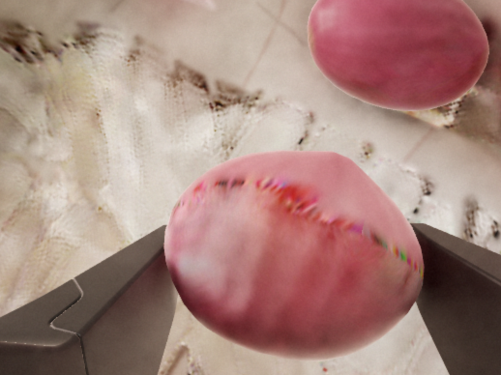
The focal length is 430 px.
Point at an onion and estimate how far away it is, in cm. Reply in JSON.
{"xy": [330, 229], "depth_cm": 7.3}
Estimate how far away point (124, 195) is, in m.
0.193
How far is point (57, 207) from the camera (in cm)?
20.1
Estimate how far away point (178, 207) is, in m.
0.084
